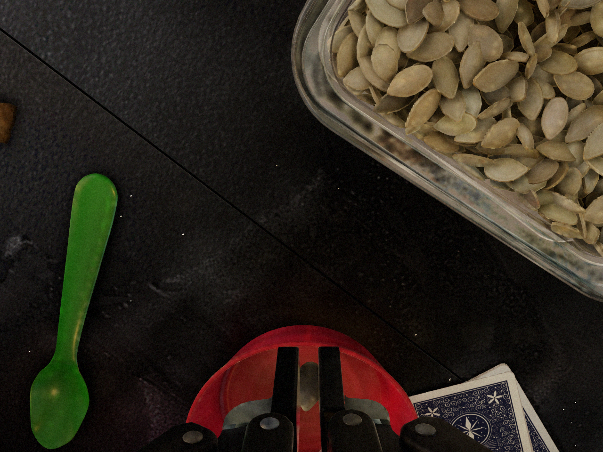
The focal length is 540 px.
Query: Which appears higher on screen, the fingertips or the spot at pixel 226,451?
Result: In the image, the fingertips appear higher than the spot at pixel 226,451.
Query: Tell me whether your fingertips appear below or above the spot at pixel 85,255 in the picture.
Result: In the picture, the fingertips are below the spot at pixel 85,255.
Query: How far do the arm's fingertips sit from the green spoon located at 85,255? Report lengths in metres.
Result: The green spoon located at 85,255 is 0.160 m away.
